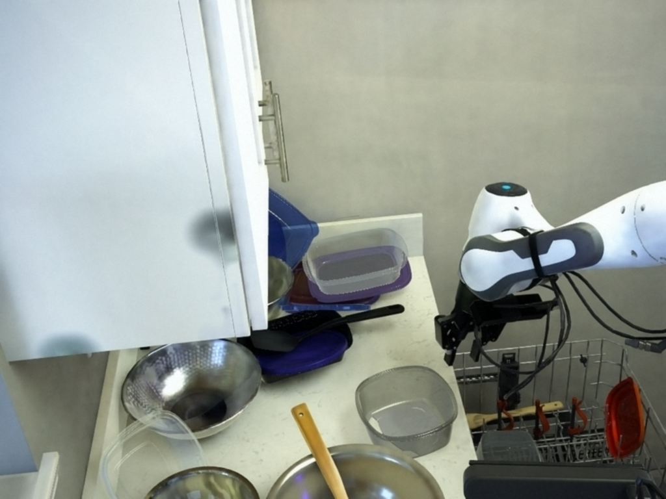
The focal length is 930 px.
* **viewer distance to the black utensil at x=285, y=344:** 1.84m.
* **viewer distance to the clear plastic container at x=424, y=428:** 1.68m.
* **viewer distance to the wooden spoon at x=307, y=428:** 1.54m.
* **viewer distance to the spot at x=194, y=249:** 1.13m.
* **viewer distance to the spot at x=356, y=127:** 1.94m.
* **viewer distance to the cabinet door at x=250, y=203:** 1.13m.
